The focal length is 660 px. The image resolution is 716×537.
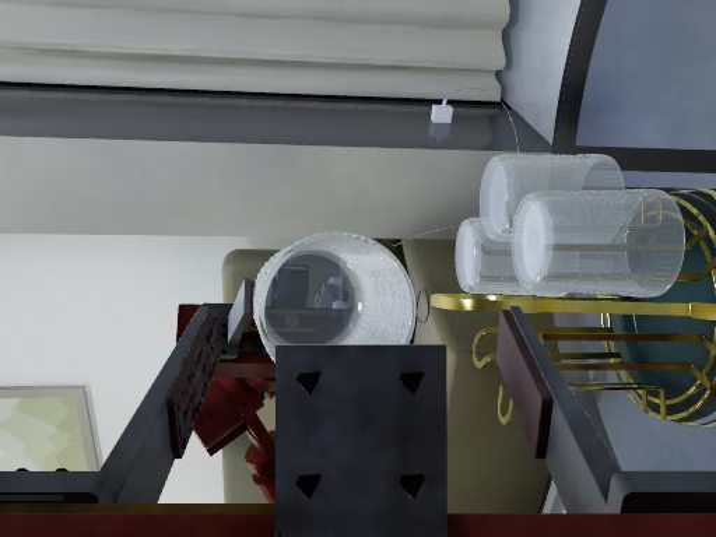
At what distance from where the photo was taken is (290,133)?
1.82m

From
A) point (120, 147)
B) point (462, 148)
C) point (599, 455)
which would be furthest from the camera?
point (462, 148)

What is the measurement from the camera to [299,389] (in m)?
0.10

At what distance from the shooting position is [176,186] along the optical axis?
5.802 feet

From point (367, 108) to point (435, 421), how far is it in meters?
2.05

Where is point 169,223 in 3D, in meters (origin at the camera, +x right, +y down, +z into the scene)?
(-0.517, -0.125, 1.819)

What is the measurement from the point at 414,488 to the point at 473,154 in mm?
1773

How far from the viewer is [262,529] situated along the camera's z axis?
113 millimetres

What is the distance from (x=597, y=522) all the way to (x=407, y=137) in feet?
5.90

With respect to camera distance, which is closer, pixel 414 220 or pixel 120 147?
pixel 120 147

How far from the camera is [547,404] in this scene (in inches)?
6.74

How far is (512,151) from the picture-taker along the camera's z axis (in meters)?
1.82

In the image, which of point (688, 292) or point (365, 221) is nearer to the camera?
point (688, 292)

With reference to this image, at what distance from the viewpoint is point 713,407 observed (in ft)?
1.65

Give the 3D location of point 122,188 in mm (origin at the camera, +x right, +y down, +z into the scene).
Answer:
(-624, -213, 1754)

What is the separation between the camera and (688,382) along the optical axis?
1.803 feet

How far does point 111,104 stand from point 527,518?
204.2 cm
